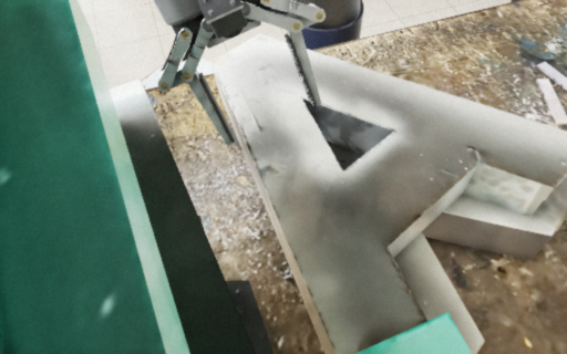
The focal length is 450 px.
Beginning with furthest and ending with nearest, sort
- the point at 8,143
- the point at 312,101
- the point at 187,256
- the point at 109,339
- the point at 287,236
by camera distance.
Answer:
1. the point at 312,101
2. the point at 287,236
3. the point at 187,256
4. the point at 8,143
5. the point at 109,339

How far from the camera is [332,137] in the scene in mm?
478

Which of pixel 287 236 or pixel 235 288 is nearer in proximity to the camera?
pixel 287 236

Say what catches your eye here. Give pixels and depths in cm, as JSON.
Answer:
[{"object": "short strip", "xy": [546, 94], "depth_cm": 58.2}, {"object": "white letter", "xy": [342, 281], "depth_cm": 34.2}]

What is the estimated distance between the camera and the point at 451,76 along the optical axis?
61.1 cm

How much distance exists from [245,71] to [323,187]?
168 millimetres

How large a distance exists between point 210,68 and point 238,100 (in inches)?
20.78

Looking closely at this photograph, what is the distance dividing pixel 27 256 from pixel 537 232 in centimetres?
42.2

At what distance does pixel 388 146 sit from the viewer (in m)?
0.415

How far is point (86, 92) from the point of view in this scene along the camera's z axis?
0.569 ft

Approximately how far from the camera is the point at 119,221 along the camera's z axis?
0.140 meters

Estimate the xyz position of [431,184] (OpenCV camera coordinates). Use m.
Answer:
(0.129, 0.006, 0.390)

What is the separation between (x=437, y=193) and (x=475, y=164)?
4.9 cm

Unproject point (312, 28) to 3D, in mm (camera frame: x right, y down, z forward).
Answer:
(64, -326, 981)

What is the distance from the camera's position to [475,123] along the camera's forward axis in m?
0.428

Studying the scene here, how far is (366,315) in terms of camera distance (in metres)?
0.327

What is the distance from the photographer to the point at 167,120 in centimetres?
58.1

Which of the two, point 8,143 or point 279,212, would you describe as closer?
point 8,143
